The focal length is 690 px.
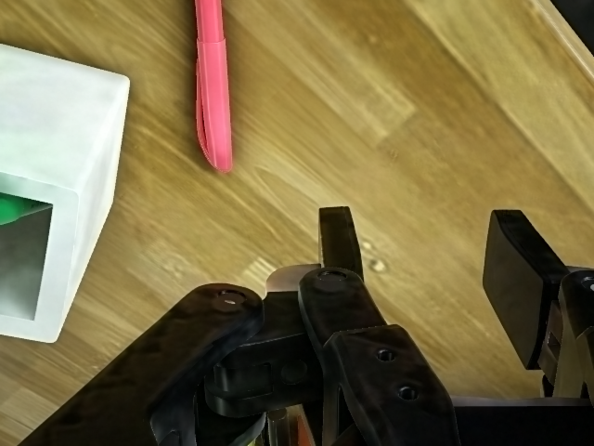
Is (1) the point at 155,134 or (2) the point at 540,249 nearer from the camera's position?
(2) the point at 540,249

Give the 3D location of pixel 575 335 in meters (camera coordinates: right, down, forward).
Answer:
(0.045, 0.018, 0.111)

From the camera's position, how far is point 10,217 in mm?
228

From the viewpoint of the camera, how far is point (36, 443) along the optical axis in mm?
87

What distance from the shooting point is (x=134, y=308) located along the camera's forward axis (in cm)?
36.8

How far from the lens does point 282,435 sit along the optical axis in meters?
0.41

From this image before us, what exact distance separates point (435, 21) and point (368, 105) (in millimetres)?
45

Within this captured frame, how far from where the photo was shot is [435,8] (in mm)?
285

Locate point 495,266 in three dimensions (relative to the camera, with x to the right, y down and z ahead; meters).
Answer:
(0.044, 0.010, 0.155)

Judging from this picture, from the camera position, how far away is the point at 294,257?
1.156ft

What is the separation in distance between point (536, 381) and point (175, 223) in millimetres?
230

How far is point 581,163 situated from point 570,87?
0.132 feet

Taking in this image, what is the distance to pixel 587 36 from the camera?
1.07m

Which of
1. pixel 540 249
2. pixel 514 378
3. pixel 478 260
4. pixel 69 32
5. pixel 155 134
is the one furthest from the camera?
pixel 514 378

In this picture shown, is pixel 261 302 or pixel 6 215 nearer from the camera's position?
pixel 261 302

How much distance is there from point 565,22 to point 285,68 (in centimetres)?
12.1

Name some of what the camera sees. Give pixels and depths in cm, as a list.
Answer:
- pink marker [206, 28]: 27.6 cm

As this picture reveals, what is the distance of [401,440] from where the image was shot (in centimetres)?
8.2
